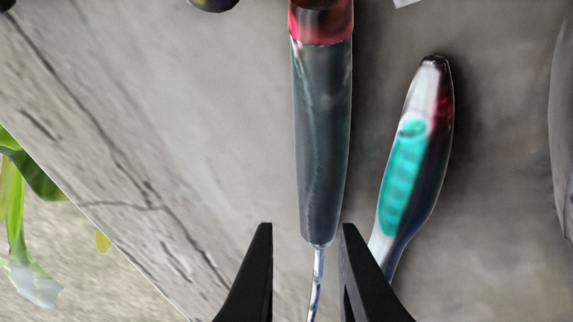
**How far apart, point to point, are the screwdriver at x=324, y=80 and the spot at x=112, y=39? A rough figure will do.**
0.06 m.

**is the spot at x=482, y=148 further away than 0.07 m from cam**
Yes.

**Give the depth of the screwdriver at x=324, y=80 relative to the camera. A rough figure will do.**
0.10 m.

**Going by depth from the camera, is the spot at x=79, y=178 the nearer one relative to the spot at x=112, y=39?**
No.

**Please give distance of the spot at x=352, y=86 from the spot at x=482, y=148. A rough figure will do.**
0.03 m.

